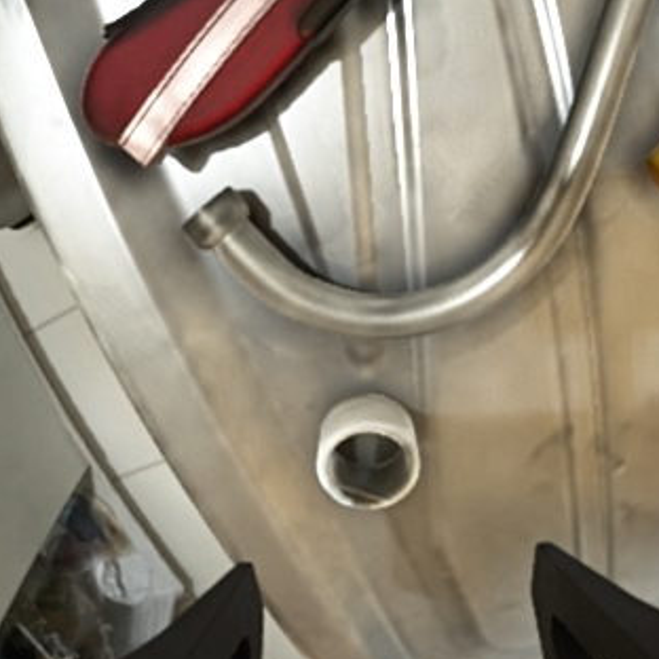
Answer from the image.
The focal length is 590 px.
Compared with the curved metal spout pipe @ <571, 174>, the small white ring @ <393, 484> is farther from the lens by 2.9 centimeters.
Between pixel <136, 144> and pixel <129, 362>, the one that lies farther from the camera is pixel <129, 362>.
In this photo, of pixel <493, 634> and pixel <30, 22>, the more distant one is pixel <493, 634>.
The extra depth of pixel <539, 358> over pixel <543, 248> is 2.4 centimeters.
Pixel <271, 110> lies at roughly 15.5 centimeters from the camera.
